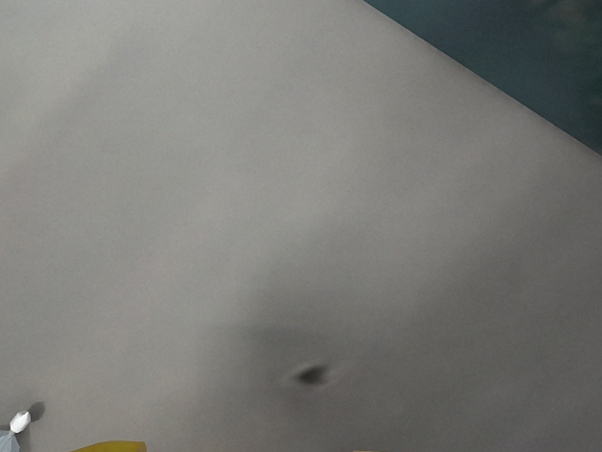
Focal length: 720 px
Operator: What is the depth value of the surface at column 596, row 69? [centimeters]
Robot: 12.2cm
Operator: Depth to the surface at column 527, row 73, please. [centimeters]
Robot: 12.3cm
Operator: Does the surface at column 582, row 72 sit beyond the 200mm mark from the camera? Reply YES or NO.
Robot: NO
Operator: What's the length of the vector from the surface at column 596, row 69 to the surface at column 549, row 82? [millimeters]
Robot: 8mm
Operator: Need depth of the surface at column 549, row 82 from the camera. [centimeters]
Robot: 12.3cm
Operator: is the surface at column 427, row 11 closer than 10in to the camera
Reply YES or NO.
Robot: YES
